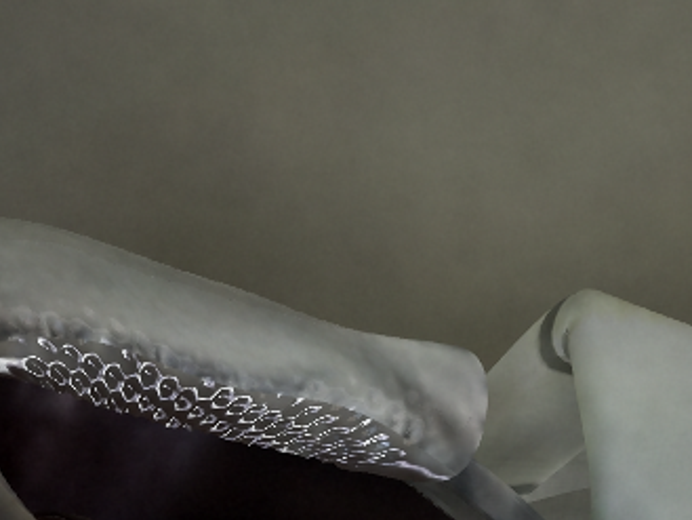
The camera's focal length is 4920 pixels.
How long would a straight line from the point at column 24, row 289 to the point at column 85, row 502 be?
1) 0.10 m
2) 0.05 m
2)
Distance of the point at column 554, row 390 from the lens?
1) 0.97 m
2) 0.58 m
2)
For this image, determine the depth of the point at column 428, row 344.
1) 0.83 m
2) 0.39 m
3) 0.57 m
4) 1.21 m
3)
